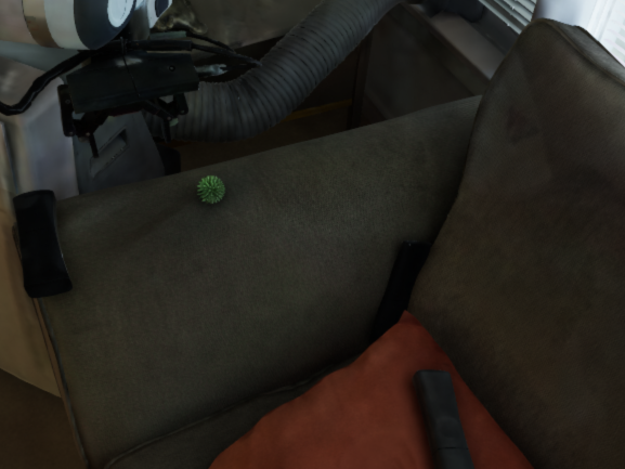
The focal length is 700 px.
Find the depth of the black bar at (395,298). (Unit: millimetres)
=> around 1098 mm
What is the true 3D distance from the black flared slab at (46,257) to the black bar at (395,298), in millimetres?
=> around 516 mm
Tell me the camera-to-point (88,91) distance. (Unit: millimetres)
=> around 720 mm
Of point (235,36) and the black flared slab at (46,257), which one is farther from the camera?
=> point (235,36)
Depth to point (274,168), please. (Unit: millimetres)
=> around 1068 mm
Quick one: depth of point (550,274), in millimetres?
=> around 949 mm
